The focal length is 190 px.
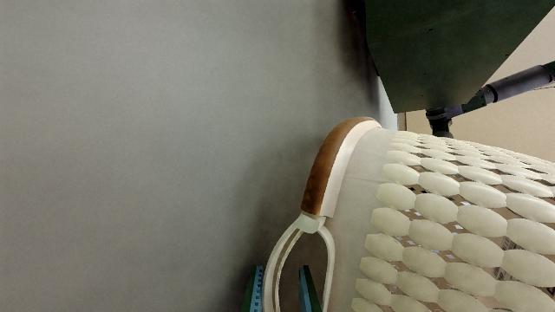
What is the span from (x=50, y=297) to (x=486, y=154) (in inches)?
8.50

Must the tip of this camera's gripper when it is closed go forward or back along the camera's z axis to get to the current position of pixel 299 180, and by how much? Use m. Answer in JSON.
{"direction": "forward", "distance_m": 0.071}

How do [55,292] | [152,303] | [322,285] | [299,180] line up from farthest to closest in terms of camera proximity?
[322,285] → [299,180] → [152,303] → [55,292]

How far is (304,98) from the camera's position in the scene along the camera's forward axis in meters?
0.217

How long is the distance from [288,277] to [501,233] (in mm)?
153

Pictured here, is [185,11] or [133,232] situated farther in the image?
[185,11]

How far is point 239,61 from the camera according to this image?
5.33 inches

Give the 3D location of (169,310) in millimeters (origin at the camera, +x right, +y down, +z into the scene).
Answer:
(-53, 76, 92)

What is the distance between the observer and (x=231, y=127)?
5.02 inches

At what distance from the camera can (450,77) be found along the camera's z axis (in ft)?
1.300

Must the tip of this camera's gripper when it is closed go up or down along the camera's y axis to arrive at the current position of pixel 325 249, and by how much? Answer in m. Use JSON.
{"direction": "down", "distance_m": 0.038}

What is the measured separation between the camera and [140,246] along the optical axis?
83mm

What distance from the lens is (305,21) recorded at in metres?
0.226

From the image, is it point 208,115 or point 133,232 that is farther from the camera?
point 208,115

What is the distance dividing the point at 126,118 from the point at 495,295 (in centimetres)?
17.1

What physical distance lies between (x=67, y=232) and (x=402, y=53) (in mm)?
417

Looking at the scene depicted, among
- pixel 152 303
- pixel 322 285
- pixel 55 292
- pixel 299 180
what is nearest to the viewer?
pixel 55 292

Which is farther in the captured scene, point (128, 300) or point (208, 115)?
point (208, 115)

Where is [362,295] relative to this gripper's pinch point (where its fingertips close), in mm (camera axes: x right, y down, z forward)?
(44, -11, -27)

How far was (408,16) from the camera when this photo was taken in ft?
0.818

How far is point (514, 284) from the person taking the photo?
0.074 m

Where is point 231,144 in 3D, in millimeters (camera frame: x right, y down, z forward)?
(-31, -8, 126)

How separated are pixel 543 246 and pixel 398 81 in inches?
16.70

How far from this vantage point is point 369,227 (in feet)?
0.328

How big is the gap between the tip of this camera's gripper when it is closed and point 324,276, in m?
0.148

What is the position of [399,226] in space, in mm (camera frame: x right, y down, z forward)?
(61, 35, 93)

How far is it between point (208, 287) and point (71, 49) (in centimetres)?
12.7
